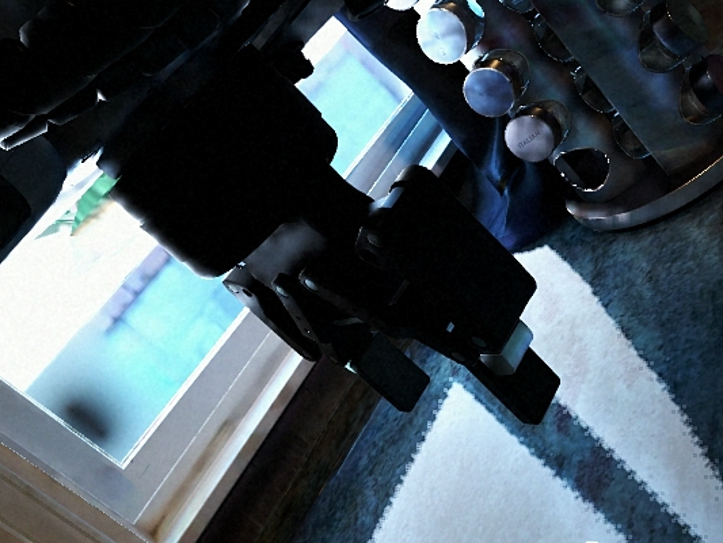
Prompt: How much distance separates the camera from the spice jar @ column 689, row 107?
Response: about 0.526 m

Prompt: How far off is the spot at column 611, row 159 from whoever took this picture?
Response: about 0.588 m

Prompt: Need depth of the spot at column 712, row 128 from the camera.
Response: about 0.543 m

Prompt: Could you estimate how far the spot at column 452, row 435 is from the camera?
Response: about 0.574 m

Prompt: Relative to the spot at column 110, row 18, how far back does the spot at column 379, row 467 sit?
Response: about 0.520 m

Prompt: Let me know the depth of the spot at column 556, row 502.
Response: about 0.441 m

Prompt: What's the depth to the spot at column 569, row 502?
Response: about 0.434 m

